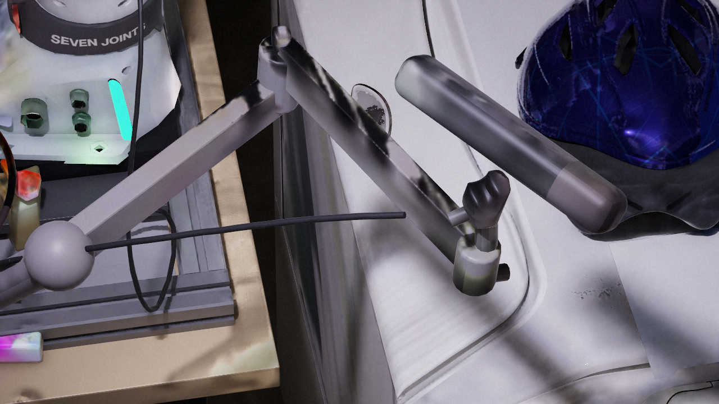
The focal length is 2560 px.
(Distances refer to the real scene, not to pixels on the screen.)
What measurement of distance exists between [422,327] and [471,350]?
4.9cm

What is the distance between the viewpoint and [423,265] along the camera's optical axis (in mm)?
2185

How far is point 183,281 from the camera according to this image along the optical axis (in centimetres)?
222.4

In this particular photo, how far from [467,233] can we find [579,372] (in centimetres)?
40.8

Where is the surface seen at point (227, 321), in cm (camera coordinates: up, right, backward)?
(-10.4, -11.5, -222.8)

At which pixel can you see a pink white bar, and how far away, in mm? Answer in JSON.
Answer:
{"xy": [17, 345], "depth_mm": 2184}

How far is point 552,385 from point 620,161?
0.19 metres

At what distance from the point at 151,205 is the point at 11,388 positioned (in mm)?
487

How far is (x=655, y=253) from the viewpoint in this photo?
212.6 cm

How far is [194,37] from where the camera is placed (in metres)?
2.46

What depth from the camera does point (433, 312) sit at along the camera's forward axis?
215.5 cm

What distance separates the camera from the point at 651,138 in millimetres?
2045

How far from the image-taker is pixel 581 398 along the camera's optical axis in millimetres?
2034

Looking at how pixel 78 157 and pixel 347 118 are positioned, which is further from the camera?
pixel 78 157

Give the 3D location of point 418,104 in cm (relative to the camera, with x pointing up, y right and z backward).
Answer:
(6.2, 3.7, -162.9)

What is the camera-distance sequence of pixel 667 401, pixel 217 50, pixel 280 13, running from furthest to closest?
pixel 217 50, pixel 280 13, pixel 667 401

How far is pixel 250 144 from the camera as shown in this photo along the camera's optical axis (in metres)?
3.40

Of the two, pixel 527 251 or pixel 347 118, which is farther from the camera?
pixel 527 251
